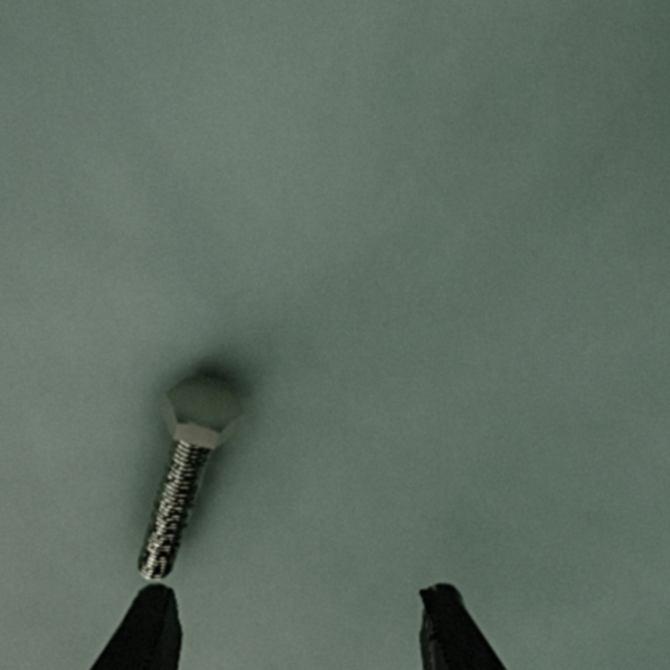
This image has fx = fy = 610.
<question>For the next grasp on the small silver bolt, shift left or shift right?</question>
<answer>Left</answer>
<question>Hey, is the hand aimed at the surface at column 158, row 26 to within about 5 cm? True or false?</question>
<answer>False</answer>
<question>Question for the scene: gripper goes 3 cm ahead in its facing direction — is the surface at column 158, row 26 still beyond it? True or false?</question>
<answer>True</answer>
<question>How far in the gripper's pointing direction does the small silver bolt lie beyond the fingertips?</question>
<answer>About 4.0 cm</answer>
